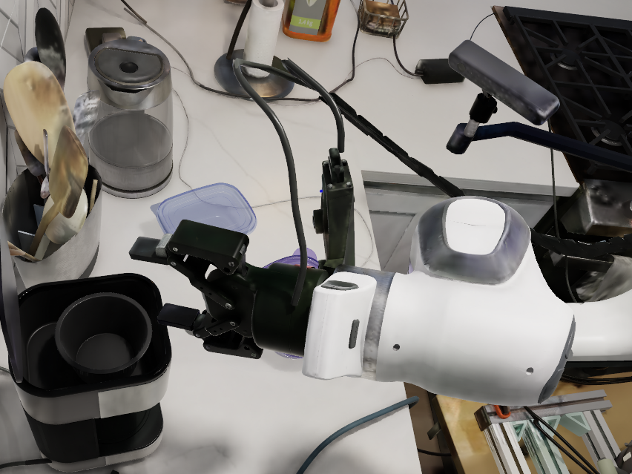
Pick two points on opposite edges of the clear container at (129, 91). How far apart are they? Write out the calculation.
Real size ~ 25.5 cm
Endpoints: (128, 36), (132, 190)
Apparent size = sqrt((132 - 128)**2 + (190 - 36)**2) = 154 px
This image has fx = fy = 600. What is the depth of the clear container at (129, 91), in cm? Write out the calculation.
Depth = focal length * real size / apparent size = 600 * 25.5 / 154 = 99.4 cm
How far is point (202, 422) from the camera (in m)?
0.88
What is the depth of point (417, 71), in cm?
144.7
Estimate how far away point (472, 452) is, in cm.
112.8
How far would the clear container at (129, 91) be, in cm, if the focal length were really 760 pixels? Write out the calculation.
Depth = focal length * real size / apparent size = 760 * 25.5 / 154 = 125.8 cm
